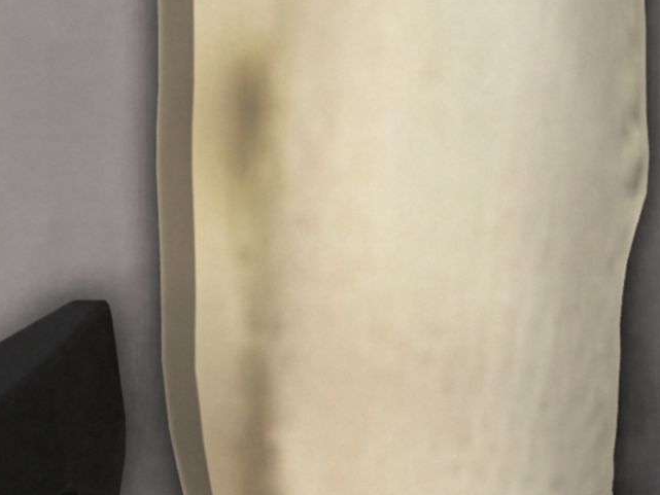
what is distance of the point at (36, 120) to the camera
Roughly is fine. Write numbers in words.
eleven centimetres

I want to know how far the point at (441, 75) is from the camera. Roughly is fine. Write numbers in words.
nine centimetres

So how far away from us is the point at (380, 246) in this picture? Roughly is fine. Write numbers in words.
nine centimetres

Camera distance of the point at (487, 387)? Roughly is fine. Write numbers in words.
nine centimetres

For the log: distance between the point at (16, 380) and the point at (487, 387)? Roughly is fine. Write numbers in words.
three centimetres

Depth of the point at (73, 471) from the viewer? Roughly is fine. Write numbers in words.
nine centimetres

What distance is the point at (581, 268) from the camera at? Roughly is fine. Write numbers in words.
nine centimetres

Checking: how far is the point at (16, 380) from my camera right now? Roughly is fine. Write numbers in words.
seven centimetres

